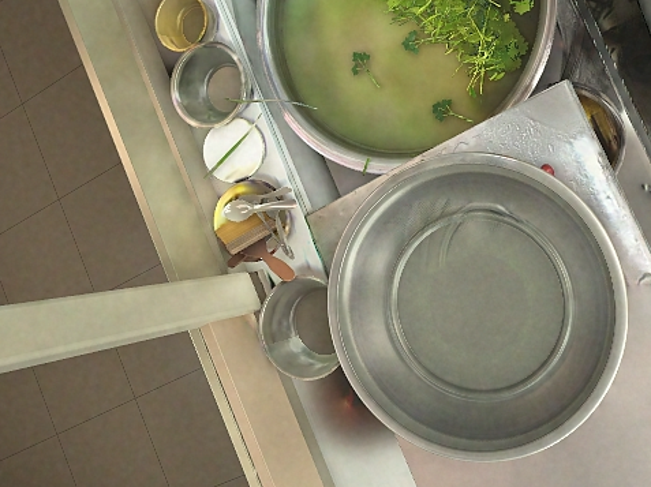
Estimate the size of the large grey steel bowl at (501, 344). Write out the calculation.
Actual size ≈ 53.7 cm
Edge pixels: (478, 151), (478, 462)
Size in the image = 462 - 151 = 311 px
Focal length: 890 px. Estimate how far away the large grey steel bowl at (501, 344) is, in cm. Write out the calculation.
Depth = focal length * actual size / size in the image = 890 * 53.7 / 311 = 153.7 cm
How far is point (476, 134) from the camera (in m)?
1.713
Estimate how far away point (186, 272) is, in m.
1.751
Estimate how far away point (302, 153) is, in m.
2.010
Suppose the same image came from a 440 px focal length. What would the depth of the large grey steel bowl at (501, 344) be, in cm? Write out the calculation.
Depth = focal length * actual size / size in the image = 440 * 53.7 / 311 = 76.0 cm
